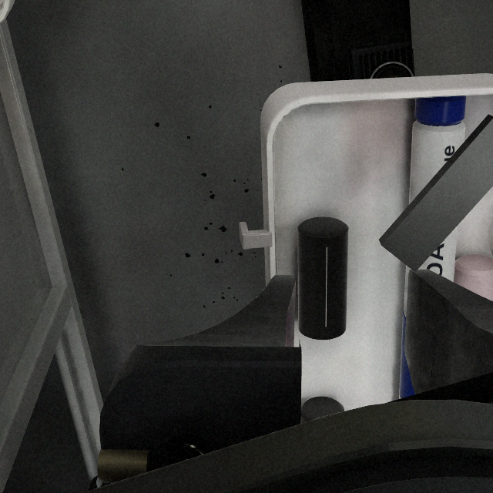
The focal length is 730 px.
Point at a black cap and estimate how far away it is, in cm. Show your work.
Pixel: (321, 256)
Opposite edges: (323, 217), (323, 340)
Size in pixels = 340 − 217 = 123 px
Actual size ≈ 3.9 cm
Distance = focal length × actual size ÷ size in pixels = 730 × 3.9 ÷ 123 = 23.1 cm
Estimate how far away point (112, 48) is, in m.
0.850
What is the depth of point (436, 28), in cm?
73.6
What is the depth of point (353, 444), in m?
0.066
